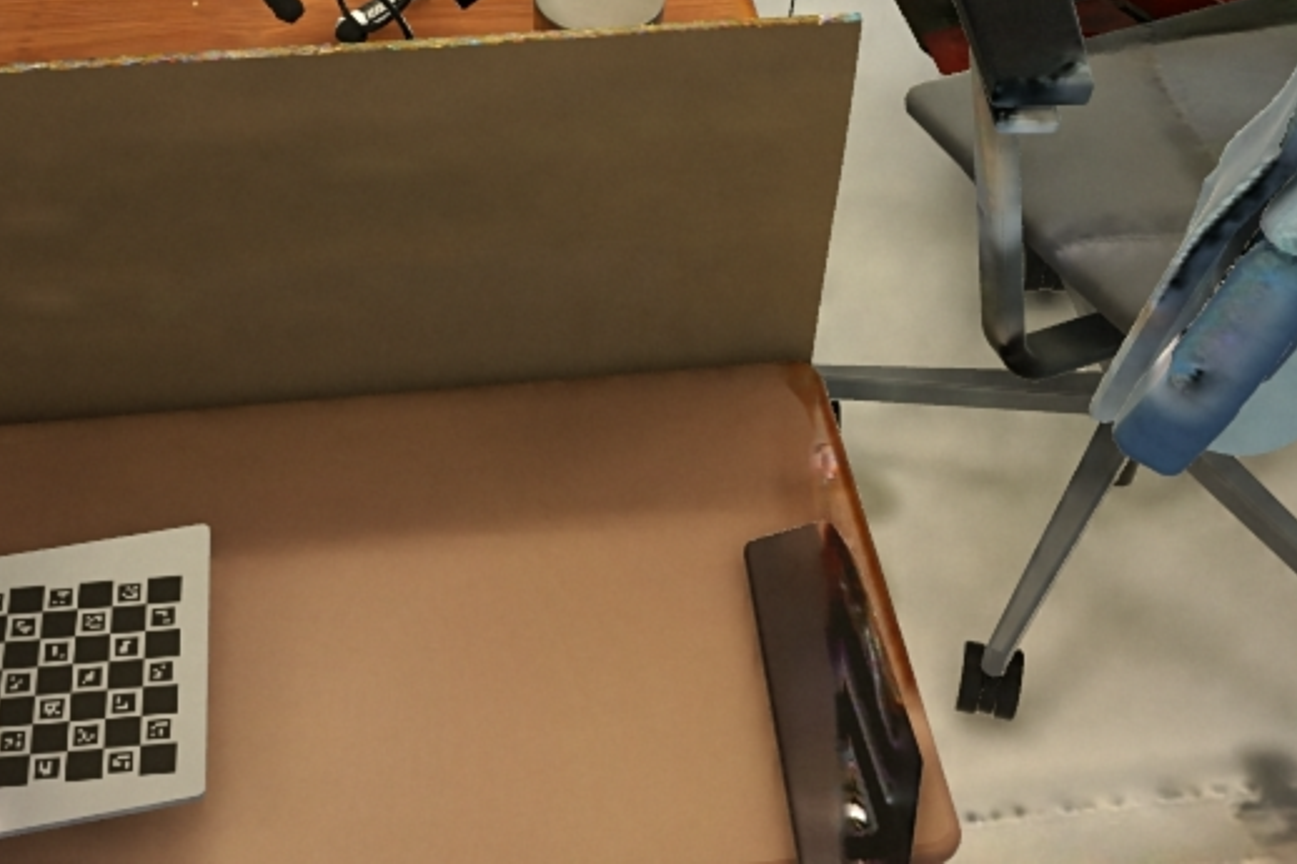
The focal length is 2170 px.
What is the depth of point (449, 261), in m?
1.405
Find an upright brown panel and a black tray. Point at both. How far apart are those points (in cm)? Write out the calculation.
Upright brown panel: at (466, 156), depth ≈ 134.3 cm
Black tray: at (862, 772), depth ≈ 124.6 cm
Difference across the image ≈ 42.9 cm
Depth difference = 134.3 − 124.6 = 9.7 cm
Straight-line distance = √(difference across the image² + depth difference²) = √(42.9² + 9.7²) = 44.0 cm
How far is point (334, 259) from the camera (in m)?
1.388
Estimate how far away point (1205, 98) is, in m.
2.014
